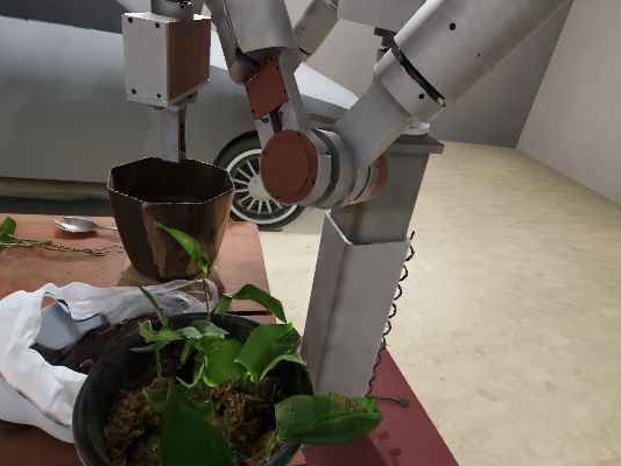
[request] Judge whether the spot at 444,51 lies more than 0.1 m away from the camera. Return JSON.
[reply] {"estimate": true}
[request] Judge whether the spot at 395,407 lies more than 0.68 m away from the camera. Return JSON.
[reply] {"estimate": true}
[request] Judge whether the potted plant at 126,399 lies more than 0.93 m away from the camera. Return JSON.
[reply] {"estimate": false}
[request] Judge whether the silver utensil at 77,227 lies more than 2 m away from the camera. Return JSON.
[reply] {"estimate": false}
[request] Judge whether the spot at 190,68 lies more than 0.37 m away from the camera. Return JSON.
[reply] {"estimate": true}
[request] Judge whether the spot at 36,62 lies more than 2.9 m away from the camera. Return JSON.
[reply] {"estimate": false}
[request] Report the depth value at the spot at 366,312. In meters, please. Return JSON.
[reply] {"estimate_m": 0.872}
[request] Tell me how far into the scene the spot at 141,153 sits, measured from the camera. In meters, please. Return JSON.
[reply] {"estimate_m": 2.224}
